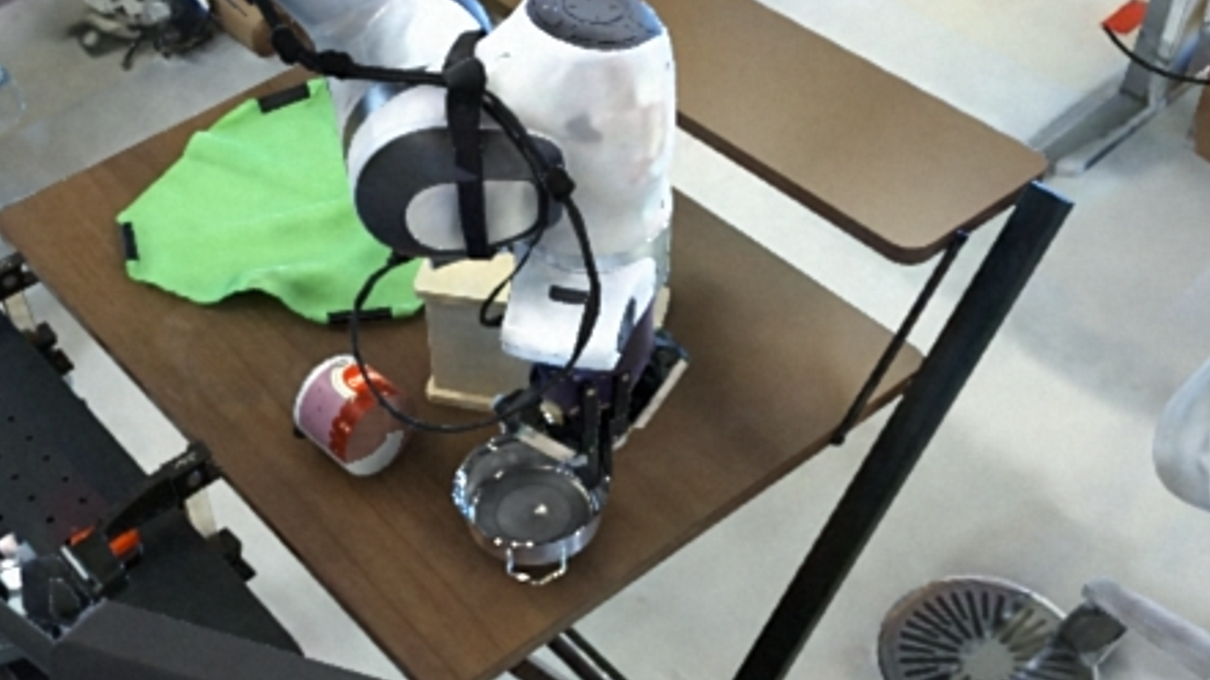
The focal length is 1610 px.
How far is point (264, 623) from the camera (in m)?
1.007
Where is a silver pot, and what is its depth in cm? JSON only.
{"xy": [525, 497], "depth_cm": 107.0}
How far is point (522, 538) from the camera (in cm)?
104.6
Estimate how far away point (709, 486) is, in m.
1.086
